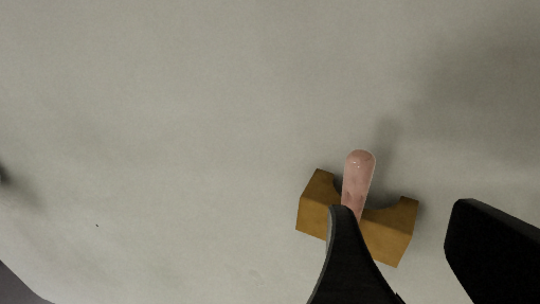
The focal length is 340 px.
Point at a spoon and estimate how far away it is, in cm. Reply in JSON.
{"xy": [351, 186], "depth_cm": 14.9}
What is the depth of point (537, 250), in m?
0.079
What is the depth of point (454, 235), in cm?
11.1
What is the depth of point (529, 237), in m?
0.084
